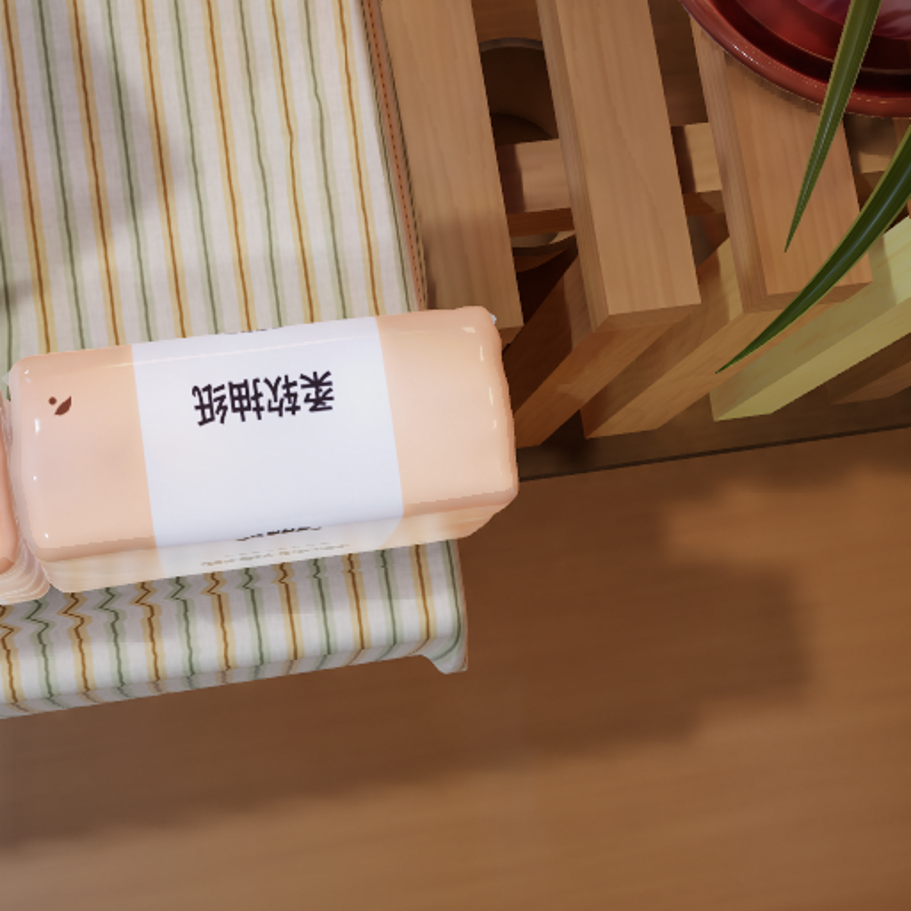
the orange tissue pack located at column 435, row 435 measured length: 11.1 centimeters
